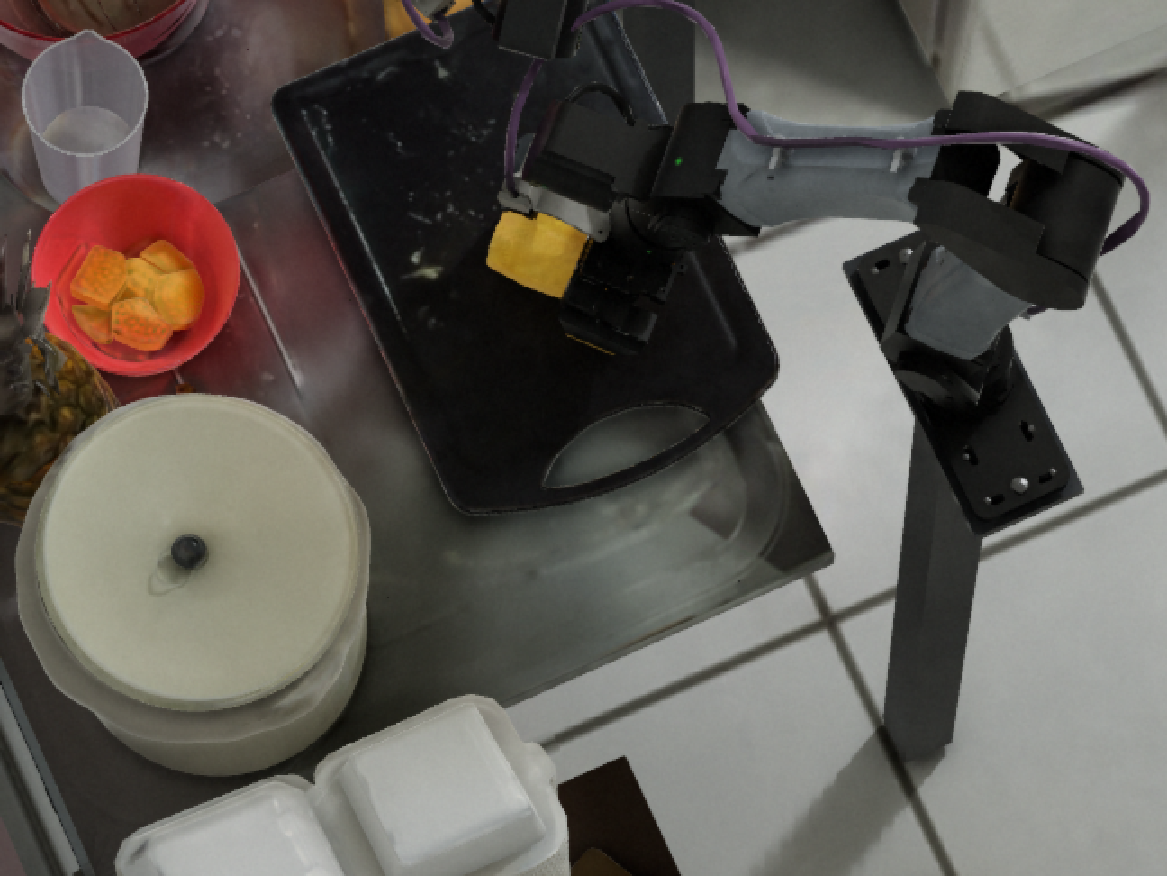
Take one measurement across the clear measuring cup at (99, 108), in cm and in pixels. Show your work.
Physical size ~ 8.2 cm
Edge pixels: (29, 129), (147, 95)
Apparent size = sqrt((147 - 29)**2 + (129 - 95)**2) = 123 px
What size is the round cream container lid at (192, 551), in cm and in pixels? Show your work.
Physical size ~ 20.2 cm
Edge pixels: (36, 551), (359, 551)
Apparent size = 359 - 36 = 323 px
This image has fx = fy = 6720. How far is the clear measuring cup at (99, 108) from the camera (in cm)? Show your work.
Distance from the camera = focal length * physical size / apparent size = 6720 * 8.2 / 123 = 448.0 cm
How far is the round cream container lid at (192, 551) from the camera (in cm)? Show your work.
Distance from the camera = focal length * physical size / apparent size = 6720 * 20.2 / 323 = 420.3 cm
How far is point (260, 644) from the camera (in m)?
4.207
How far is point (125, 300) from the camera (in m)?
4.481
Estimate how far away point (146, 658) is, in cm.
419.9
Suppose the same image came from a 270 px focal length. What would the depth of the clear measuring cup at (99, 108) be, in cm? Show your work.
Distance from the camera = focal length * physical size / apparent size = 270 * 8.2 / 123 = 18.0 cm
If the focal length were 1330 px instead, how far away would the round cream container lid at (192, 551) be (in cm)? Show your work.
Distance from the camera = focal length * physical size / apparent size = 1330 * 20.2 / 323 = 83.2 cm
